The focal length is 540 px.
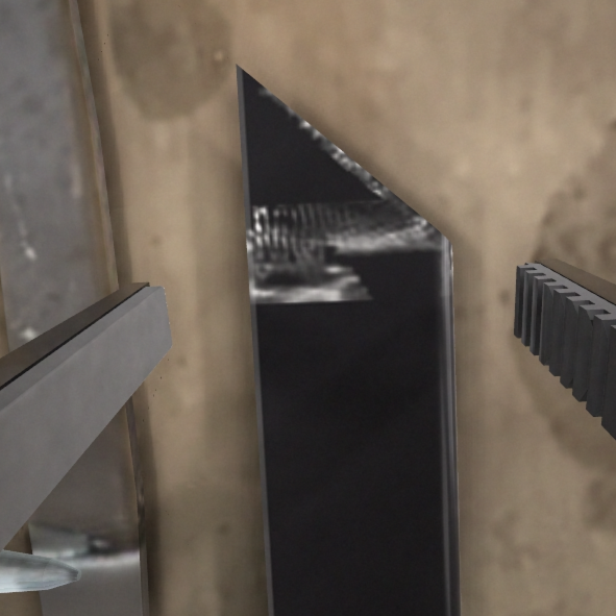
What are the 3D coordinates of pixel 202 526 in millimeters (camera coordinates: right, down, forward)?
(-26, 54, 133)

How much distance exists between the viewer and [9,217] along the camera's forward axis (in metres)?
0.124

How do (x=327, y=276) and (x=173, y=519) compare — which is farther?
(x=173, y=519)

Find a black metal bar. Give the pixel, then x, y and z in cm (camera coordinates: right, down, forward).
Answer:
(324,388), at (0.3, 1.7, 11.2)

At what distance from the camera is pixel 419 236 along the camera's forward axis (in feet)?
0.355

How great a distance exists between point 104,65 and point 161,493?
103mm

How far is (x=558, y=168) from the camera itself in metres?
0.121

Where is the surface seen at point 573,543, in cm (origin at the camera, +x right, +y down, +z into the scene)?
(6.3, 5.6, 12.8)

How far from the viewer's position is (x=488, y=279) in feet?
0.408

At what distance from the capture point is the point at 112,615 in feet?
0.429

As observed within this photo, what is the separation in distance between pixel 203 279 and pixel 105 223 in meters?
0.025

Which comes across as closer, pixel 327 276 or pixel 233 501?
pixel 327 276

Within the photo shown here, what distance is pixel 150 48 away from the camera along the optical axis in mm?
125

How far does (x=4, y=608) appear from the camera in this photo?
0.139m

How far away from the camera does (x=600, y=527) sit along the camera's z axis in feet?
0.418

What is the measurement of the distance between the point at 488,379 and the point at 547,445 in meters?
0.021

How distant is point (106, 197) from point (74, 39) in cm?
3.4
